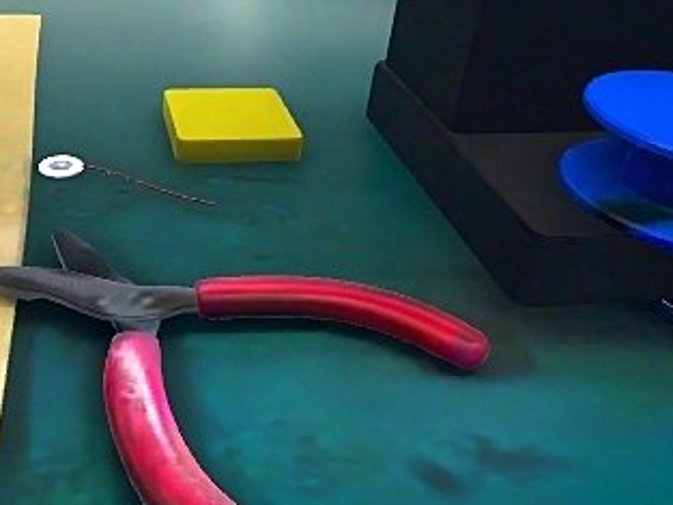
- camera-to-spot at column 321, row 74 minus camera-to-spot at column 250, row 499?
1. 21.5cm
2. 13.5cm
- 1
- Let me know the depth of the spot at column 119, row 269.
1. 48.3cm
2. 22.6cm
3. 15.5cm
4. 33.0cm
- 2
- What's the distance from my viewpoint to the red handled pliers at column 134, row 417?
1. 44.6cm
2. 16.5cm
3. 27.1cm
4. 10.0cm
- 2
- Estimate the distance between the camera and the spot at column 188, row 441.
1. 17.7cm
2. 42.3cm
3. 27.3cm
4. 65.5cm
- 1
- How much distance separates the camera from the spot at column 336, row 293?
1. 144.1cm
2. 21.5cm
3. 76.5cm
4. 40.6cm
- 2
